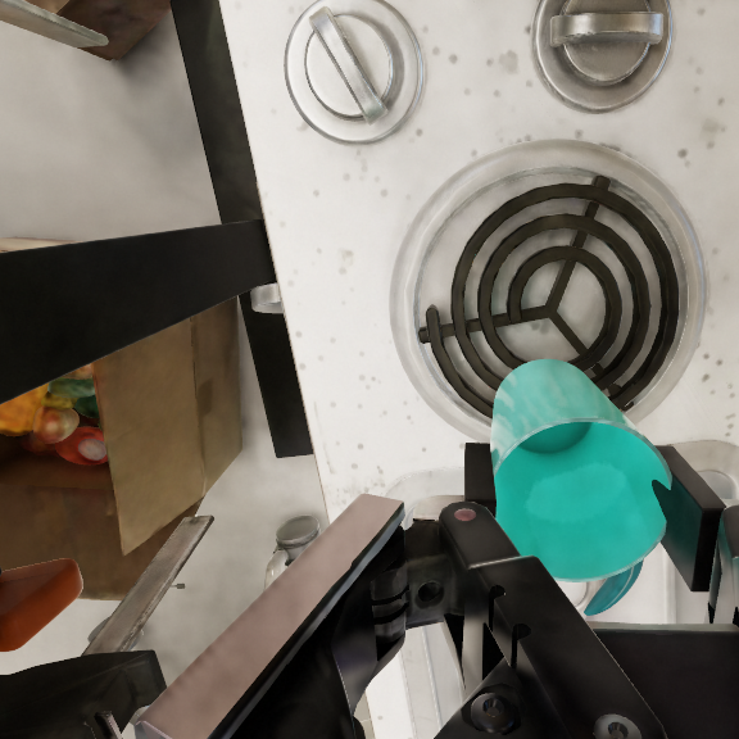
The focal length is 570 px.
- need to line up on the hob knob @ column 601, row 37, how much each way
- 0.019 metres right / 0.128 metres up.
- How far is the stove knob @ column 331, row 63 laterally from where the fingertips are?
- 0.078 metres left.
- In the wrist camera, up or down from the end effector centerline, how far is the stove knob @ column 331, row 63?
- 0.120 metres up.
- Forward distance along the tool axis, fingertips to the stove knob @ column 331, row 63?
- 0.085 metres.
